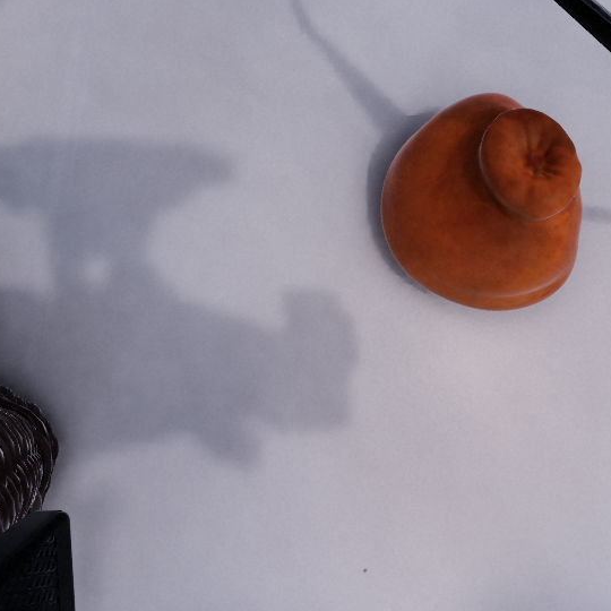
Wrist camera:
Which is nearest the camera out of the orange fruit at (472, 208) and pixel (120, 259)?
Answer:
That would be the orange fruit at (472, 208).
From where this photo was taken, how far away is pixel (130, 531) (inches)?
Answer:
Pixel (130, 531) sits about 8.2 in away.
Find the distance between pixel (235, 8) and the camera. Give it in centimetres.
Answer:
The depth is 18.9 cm.
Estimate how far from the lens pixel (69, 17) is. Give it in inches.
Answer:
Roughly 7.6 in from the viewpoint.
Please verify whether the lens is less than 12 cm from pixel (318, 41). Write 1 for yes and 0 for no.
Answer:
0
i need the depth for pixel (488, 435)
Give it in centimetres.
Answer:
Approximately 20.2 cm.
